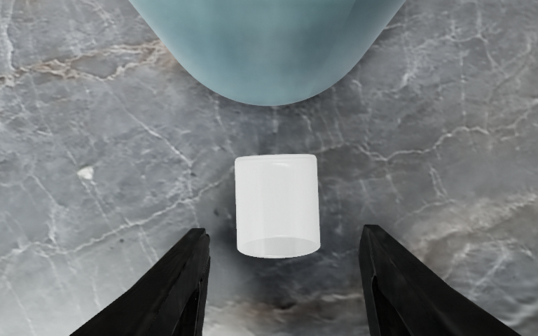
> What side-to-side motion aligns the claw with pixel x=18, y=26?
That's 9.4 centimetres left.
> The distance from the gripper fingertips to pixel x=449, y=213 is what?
Distance is 6.1 centimetres.
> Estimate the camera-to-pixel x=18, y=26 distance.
I'd say 10.8 centimetres.
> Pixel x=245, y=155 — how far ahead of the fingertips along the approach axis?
Around 2.7 centimetres forward.
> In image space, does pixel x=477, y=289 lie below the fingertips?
Yes.
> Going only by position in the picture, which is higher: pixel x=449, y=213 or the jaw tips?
Pixel x=449, y=213 is higher in the picture.
